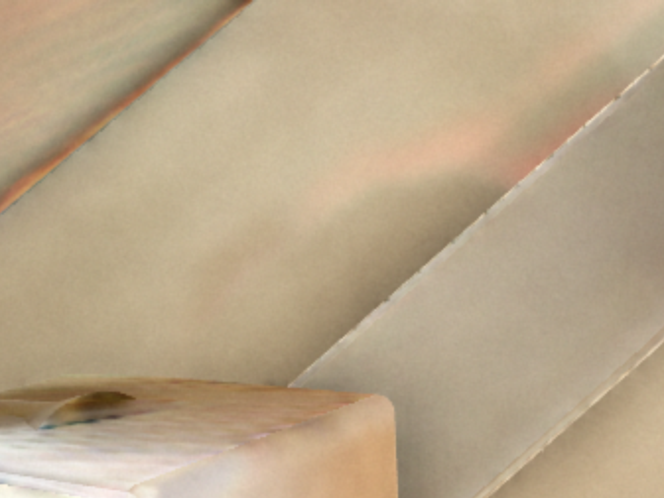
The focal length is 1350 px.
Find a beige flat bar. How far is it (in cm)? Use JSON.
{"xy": [527, 278], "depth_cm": 11.4}
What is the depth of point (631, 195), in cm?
11.3
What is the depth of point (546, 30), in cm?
14.3
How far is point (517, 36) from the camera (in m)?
0.143
